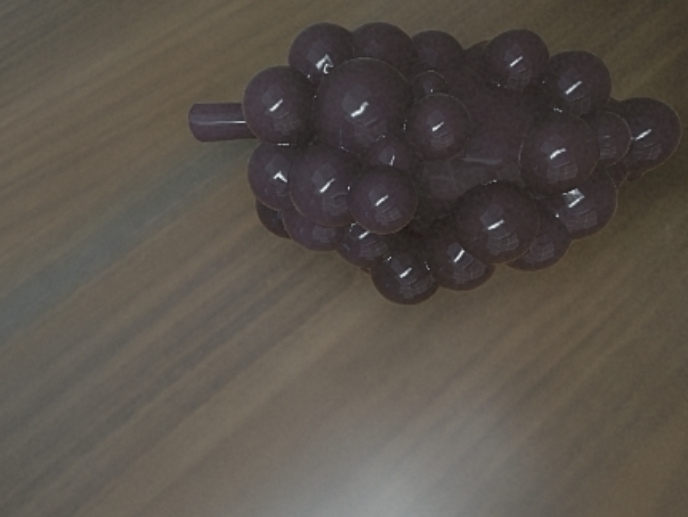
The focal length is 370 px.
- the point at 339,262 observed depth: 13.6 cm.
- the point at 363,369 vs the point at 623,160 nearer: The point at 623,160.
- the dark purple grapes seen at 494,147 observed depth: 8.8 cm.
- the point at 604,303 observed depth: 11.9 cm.
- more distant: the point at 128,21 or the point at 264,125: The point at 128,21.
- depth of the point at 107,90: 17.1 cm.
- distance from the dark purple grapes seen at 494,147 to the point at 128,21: 19.1 cm.
